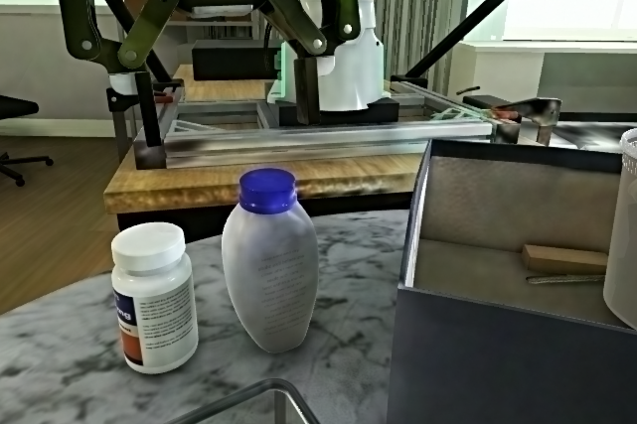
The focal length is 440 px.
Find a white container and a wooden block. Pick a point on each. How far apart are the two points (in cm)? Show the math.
White container: at (286, 244), depth ≈ 29.3 cm
Wooden block: at (552, 258), depth ≈ 42.0 cm
Difference in the image plane ≈ 25.1 cm
Depth difference = 42.0 - 29.3 = 12.7 cm
Straight-line distance = √(difference in the image plane² + depth difference²) = √(25.1² + 12.7²) = 28.1 cm
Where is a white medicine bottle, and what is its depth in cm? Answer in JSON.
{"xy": [162, 330], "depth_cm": 29.4}
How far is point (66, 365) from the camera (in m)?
0.31
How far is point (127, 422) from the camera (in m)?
0.27
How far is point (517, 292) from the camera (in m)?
0.39
